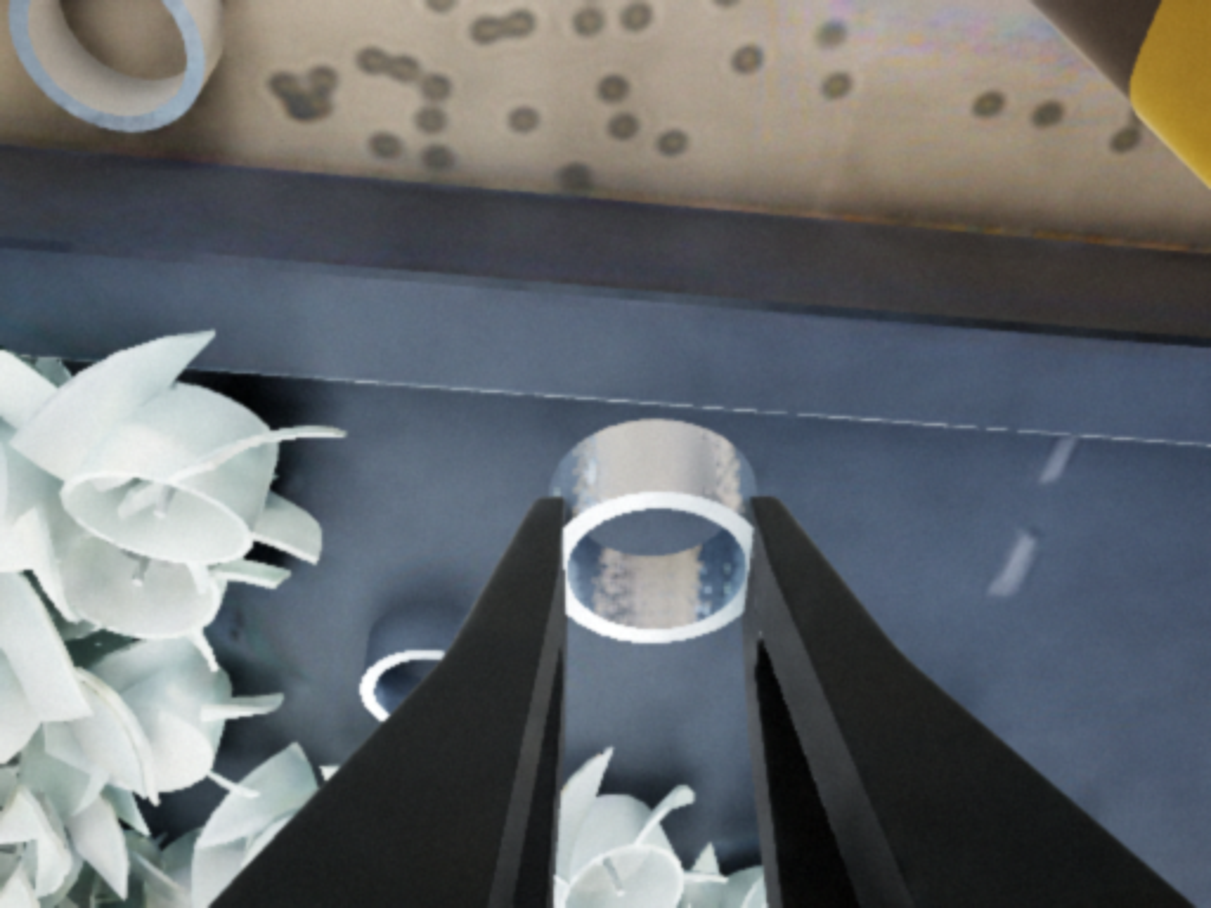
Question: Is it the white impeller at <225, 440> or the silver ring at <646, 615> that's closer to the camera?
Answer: the silver ring

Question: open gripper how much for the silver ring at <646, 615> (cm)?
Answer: 1.9 centimetres

